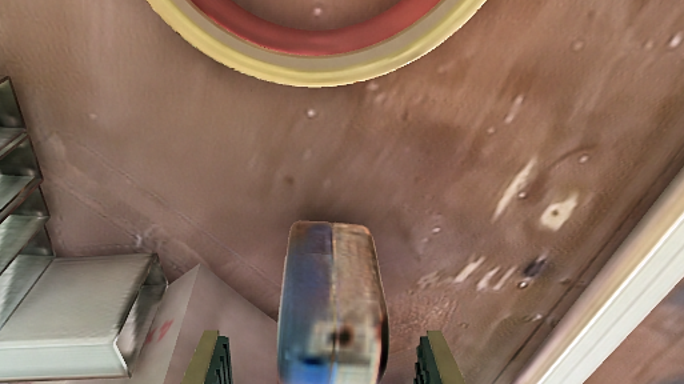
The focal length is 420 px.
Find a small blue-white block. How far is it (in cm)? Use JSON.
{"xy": [320, 314], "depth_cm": 10.7}
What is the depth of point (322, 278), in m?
0.119
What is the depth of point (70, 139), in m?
0.143
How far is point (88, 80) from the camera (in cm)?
13.2
